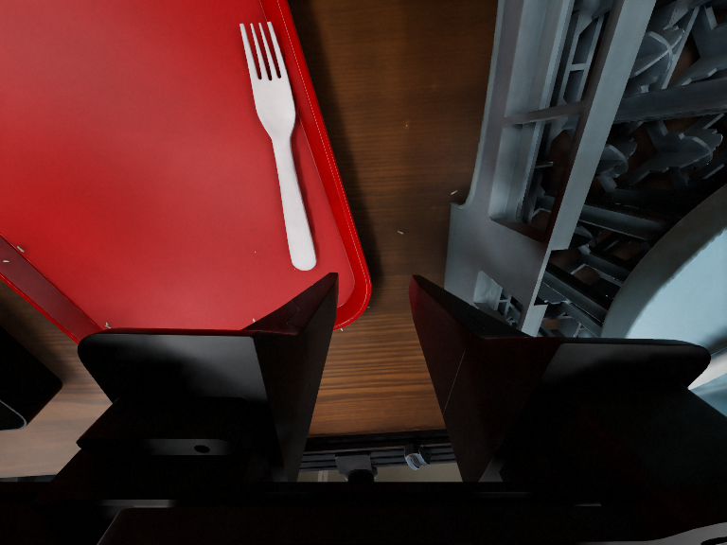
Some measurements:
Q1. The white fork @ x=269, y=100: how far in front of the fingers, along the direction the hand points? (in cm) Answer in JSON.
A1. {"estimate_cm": 9.1}

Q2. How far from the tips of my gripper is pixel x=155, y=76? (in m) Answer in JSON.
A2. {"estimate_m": 0.193}

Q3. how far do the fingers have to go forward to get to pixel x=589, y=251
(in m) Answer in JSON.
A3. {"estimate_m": 0.081}

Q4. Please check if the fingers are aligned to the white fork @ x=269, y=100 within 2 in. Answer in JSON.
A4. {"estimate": false}

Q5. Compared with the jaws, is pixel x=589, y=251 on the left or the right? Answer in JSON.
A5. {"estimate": "right"}

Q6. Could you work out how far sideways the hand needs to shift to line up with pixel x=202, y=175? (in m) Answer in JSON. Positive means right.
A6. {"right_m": -0.126}

